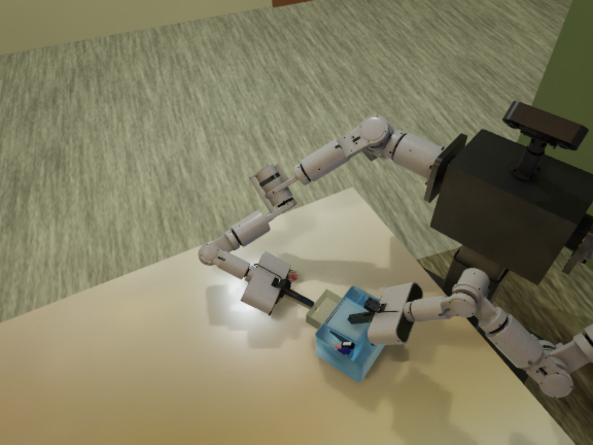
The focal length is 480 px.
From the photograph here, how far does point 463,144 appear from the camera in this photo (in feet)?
4.19

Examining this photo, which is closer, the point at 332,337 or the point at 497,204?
the point at 497,204

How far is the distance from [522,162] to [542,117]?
0.14 m

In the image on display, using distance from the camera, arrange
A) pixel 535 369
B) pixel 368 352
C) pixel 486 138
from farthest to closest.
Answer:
pixel 368 352 > pixel 486 138 > pixel 535 369

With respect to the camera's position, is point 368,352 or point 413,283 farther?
point 368,352

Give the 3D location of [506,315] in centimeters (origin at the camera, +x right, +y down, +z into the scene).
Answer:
(44.7, 19.9, 102.8)

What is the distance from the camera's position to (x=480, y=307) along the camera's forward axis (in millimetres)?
1040

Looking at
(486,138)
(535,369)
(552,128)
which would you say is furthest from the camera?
(486,138)

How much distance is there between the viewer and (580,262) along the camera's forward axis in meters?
1.11

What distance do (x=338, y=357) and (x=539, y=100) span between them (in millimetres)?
1451

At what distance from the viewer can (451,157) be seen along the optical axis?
124.3 cm

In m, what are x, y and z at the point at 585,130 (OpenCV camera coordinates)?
(0.565, -0.180, 0.949)

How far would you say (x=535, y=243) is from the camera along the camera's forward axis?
1.12m

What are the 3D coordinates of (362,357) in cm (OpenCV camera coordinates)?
(18.1, 36.7, 129.4)

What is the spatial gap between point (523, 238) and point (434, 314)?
29.8cm

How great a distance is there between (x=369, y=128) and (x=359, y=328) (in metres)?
0.54

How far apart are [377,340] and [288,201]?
48.6cm

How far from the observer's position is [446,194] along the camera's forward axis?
1215mm

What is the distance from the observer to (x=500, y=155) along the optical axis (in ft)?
3.85

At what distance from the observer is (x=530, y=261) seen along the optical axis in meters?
1.17

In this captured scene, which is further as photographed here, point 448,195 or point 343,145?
point 343,145

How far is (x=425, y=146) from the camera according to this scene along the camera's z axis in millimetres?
1272

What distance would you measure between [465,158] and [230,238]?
659mm
